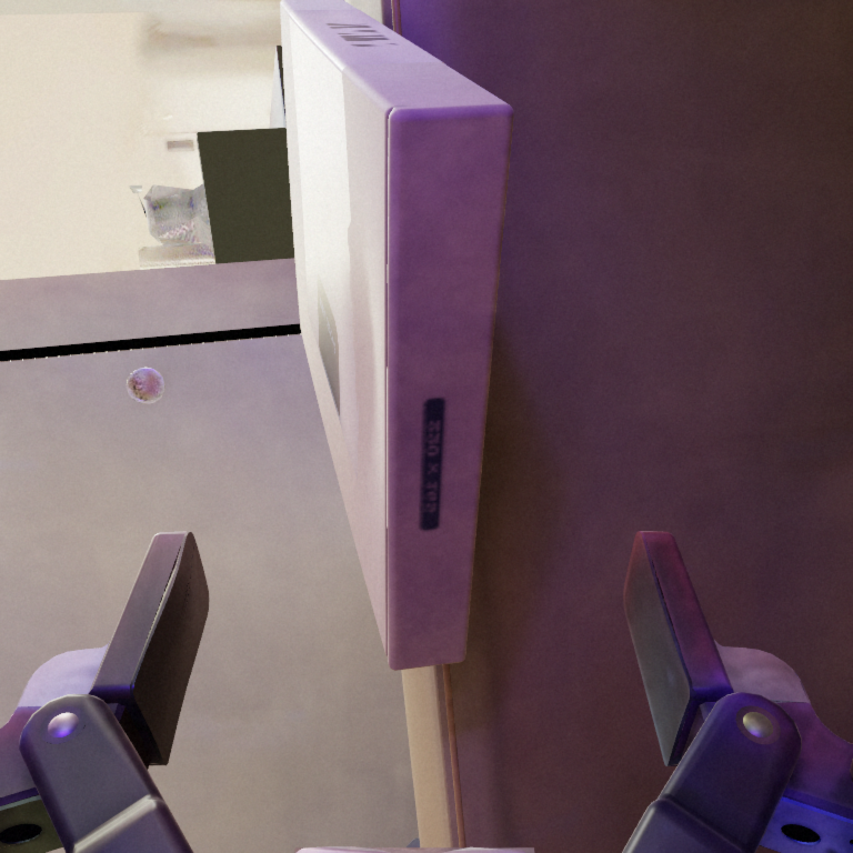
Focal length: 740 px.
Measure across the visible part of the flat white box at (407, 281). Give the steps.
Actual span ~ 17.9 cm
Edges: (395, 32), (428, 666)
Span in pixels = sqrt((428 - 395)**2 + (666 - 32)**2) = 635 px
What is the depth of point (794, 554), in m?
0.315
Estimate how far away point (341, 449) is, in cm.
28.0
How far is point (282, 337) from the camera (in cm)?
146.5
